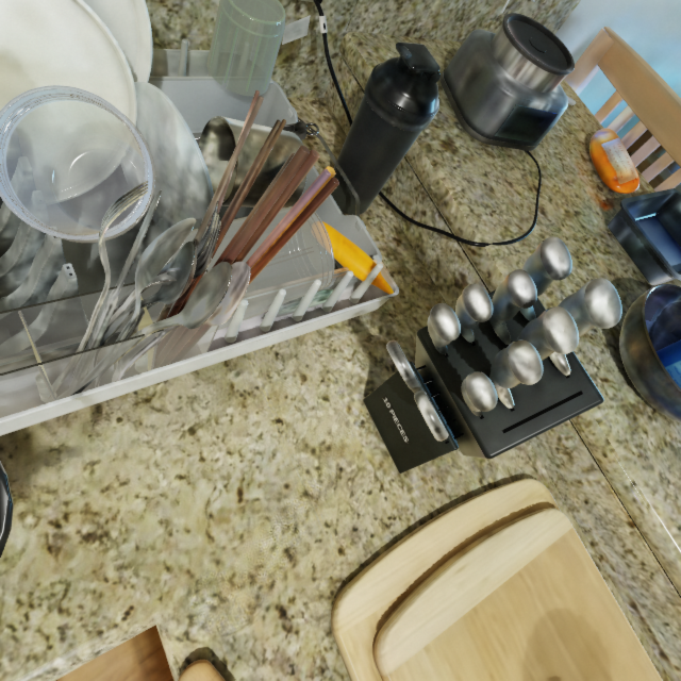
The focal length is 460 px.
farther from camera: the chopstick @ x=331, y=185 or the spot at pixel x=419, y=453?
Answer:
I'd go with the spot at pixel x=419, y=453.
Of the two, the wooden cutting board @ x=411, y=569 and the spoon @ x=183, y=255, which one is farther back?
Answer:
The wooden cutting board is deeper.
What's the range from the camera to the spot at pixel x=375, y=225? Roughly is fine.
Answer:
The spot at pixel x=375, y=225 sits about 28 inches away.
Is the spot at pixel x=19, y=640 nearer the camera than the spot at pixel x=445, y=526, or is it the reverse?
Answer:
Closer: the spot at pixel x=19, y=640
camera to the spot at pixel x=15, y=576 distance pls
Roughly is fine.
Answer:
Roughly 14 inches from the viewpoint.
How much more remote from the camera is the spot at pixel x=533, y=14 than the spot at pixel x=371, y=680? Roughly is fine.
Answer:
Close to 17 inches.
